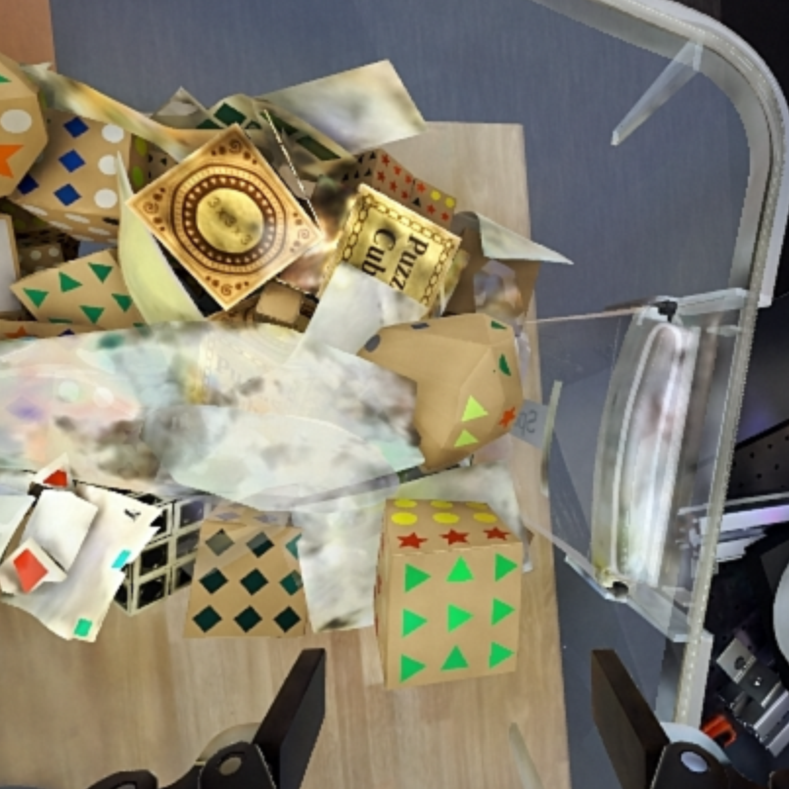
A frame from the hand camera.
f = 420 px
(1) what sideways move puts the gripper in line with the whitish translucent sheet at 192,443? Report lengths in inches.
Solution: Left: 4.7 in
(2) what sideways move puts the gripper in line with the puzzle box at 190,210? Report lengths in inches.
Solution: Left: 4.6 in
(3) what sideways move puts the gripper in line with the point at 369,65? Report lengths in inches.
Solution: Left: 1.4 in
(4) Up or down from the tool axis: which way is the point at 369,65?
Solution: Up
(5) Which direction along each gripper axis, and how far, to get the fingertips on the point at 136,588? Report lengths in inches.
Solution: Left: 6.4 in, down: 0.4 in, forward: 2.8 in
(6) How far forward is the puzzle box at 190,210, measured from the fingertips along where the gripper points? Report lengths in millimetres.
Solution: 33 mm
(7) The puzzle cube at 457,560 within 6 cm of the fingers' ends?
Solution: Yes
